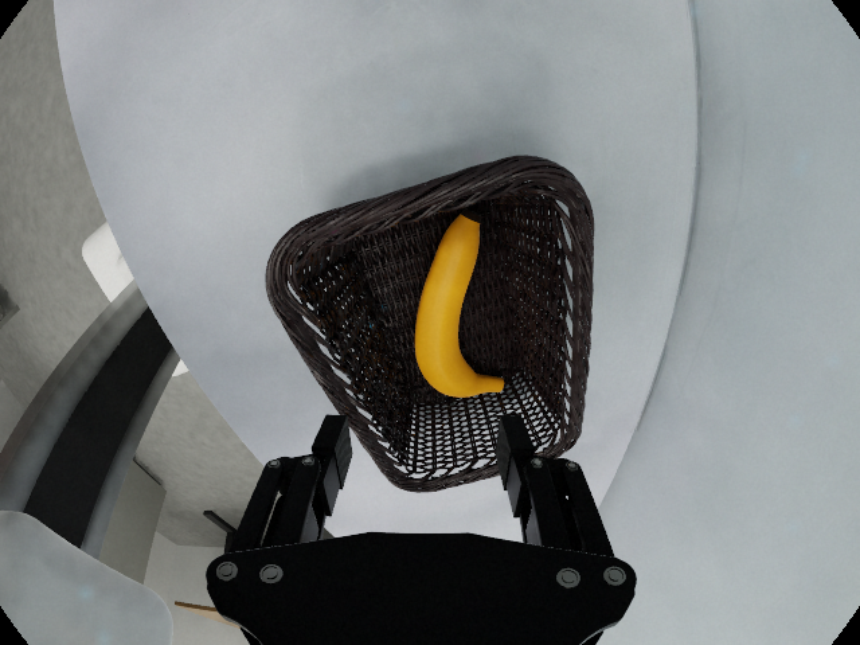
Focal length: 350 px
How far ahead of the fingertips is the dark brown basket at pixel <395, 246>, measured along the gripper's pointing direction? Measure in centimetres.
Approximately 19.3 cm.

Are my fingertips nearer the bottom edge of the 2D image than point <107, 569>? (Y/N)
N.

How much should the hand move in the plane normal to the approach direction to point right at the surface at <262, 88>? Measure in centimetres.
Aligning the claw with the surface at <262, 88> in the gripper frame takes 12.1 cm left and 17.9 cm up.

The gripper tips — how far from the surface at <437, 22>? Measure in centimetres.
Looks like 27.1 cm.

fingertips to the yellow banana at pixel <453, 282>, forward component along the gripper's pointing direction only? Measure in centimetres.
17.3 cm along the approach axis.

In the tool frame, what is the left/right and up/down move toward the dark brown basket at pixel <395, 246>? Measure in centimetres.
Move the gripper 2.6 cm left and 4.7 cm up.

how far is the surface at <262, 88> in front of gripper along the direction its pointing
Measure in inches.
Roughly 5.7 in ahead of the tips.

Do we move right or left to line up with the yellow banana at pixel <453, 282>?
Hmm, right.

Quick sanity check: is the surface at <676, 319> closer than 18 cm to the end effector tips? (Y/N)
N

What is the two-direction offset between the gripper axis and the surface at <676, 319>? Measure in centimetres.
To line the gripper up with the surface at <676, 319> in its own frame, it should move 33.3 cm right and 4.2 cm down.

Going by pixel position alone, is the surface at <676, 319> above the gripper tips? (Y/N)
Y.

